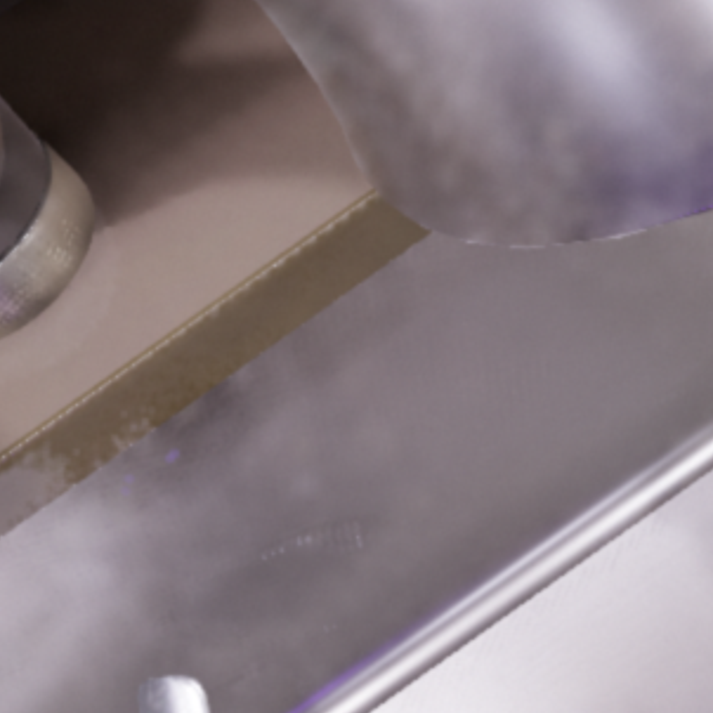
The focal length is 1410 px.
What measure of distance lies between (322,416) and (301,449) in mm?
11

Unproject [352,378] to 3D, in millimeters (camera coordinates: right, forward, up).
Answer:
(-1, 364, -6)

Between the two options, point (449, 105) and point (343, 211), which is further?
point (343, 211)

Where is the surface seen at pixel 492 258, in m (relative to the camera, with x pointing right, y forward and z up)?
(0.034, 0.362, 0.024)

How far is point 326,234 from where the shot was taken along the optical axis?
30.7cm

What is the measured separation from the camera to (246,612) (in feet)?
1.31

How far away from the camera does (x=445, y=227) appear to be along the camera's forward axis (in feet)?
0.34

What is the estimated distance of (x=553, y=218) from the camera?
3.90 inches

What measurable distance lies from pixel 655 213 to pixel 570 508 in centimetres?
35.7

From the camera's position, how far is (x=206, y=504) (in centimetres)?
36.5

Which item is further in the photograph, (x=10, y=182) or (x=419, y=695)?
(x=419, y=695)

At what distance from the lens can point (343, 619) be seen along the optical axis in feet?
1.39

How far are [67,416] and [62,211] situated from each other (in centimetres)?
4.9

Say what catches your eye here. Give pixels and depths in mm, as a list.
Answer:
- tap [31, 275]: 315 mm
- silver spoon [185, 700]: 362 mm

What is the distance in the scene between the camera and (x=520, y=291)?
1.230 ft

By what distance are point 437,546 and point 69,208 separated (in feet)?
0.54

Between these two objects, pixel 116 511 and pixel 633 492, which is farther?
pixel 633 492

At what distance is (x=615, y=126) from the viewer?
0.310 ft
